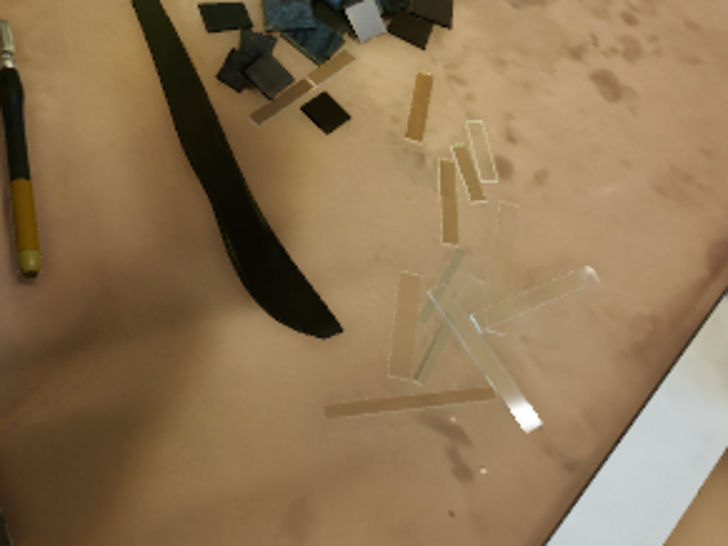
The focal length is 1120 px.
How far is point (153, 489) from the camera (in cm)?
56.5
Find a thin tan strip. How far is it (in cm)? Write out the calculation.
Pixel: (331, 412)
Edges: (322, 413), (493, 393)
Apparent size = √((493 - 322)² + (413 - 393)²) = 172 px
Actual size ≈ 10.0 cm
Depth = focal length · actual size / apparent size = 1120 · 10.0 / 172 = 65.1 cm
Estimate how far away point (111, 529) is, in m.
0.551
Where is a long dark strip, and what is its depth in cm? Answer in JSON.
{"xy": [303, 311], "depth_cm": 63.0}
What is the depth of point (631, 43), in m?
0.797
